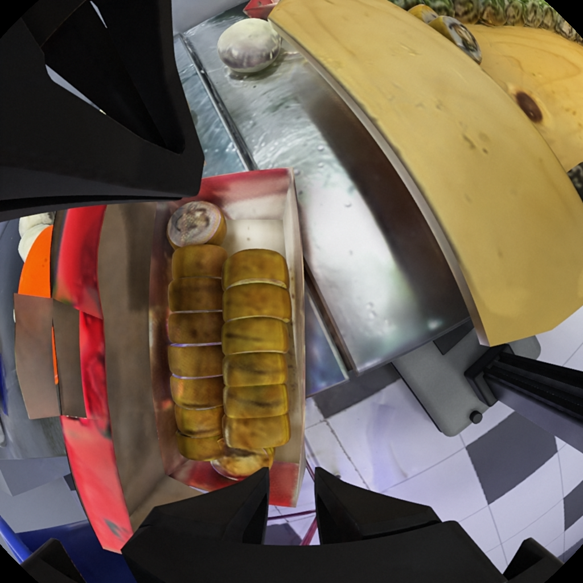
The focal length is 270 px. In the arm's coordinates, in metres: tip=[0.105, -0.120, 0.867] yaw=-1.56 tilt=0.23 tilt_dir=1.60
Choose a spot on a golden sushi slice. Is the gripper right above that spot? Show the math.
Golden sushi slice: at (248, 365)
Where the gripper would land: (347, 335)
Offset right in the picture: about -0.034 m
Offset up in the picture: about 0.049 m (measured parallel to the ground, though from here the point appears below the landing spot)
Picture right, in the arm's axes = (cos(yaw), sin(yaw)) = (cos(-1.56), sin(-1.56)) = (0.011, -1.000)
Picture up, in the arm's axes = (-sin(yaw), cos(yaw)) = (1.000, 0.011)
Move = offset right * picture right + offset up * picture up = -0.034 * (0.011, -1.000) + 0.049 * (1.000, 0.011) = (0.049, 0.035) m
New position = tip + move = (0.105, -0.120) + (0.049, 0.035) = (0.154, -0.085) m
Distance to move = sqrt(0.049^2 + 0.035^2) = 0.060 m
Lined up (within 0.02 m)? 0.060 >= 0.02, so no
